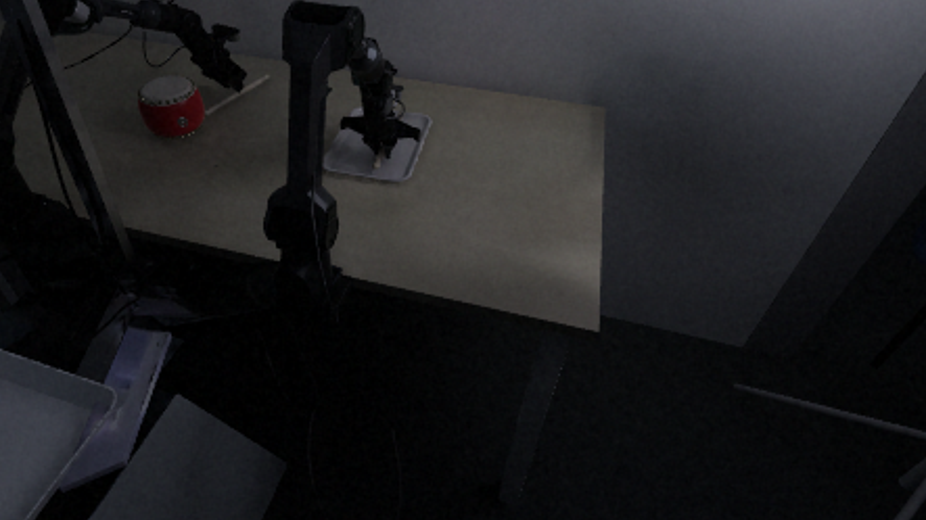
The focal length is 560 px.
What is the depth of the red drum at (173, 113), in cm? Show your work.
Real size ≈ 14.3 cm
Edge pixels: (161, 77), (181, 137)
Size in the image = √((181 - 161)² + (137 - 77)²) = 63 px
Distance = focal length · real size / size in the image = 560 · 14.3 / 63 = 127.1 cm
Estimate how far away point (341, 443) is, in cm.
149.5
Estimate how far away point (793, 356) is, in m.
1.693
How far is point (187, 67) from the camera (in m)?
1.546
